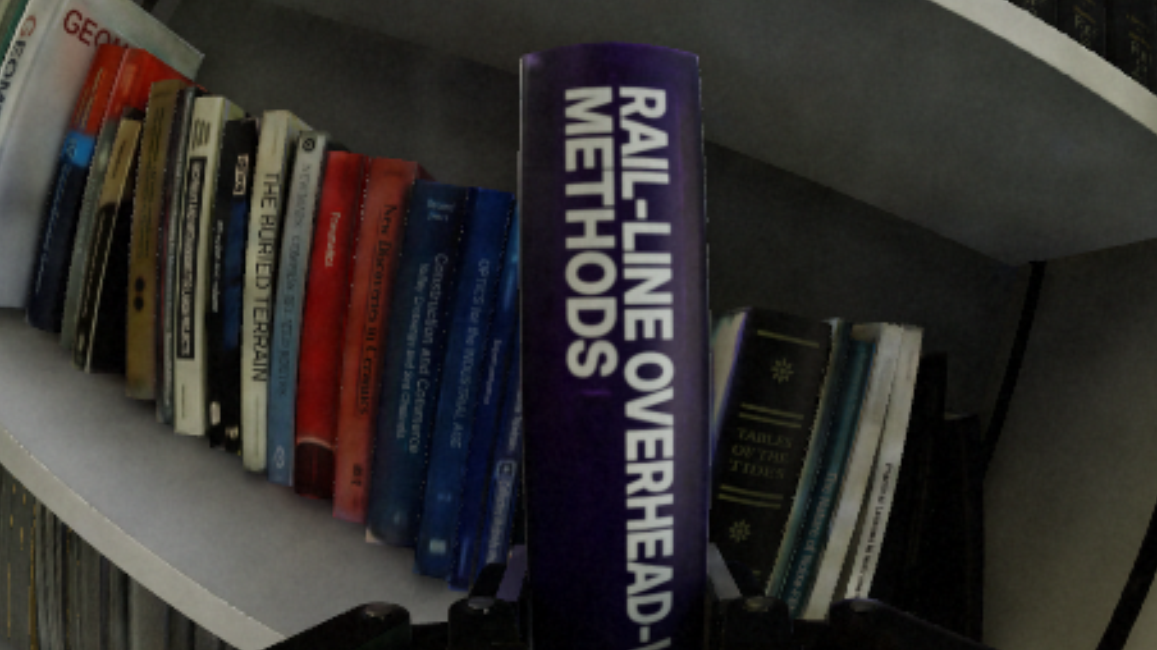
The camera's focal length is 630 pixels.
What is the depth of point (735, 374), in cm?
35.1
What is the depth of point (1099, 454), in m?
0.333
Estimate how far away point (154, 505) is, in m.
0.264
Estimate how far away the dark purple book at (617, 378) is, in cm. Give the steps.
Actual size ≈ 3.6 cm
Endpoints: (519, 378), (708, 378)
Apparent size = 708 − 519 = 189 px
Depth = focal length × actual size ÷ apparent size = 630 × 3.6 ÷ 189 = 12.0 cm
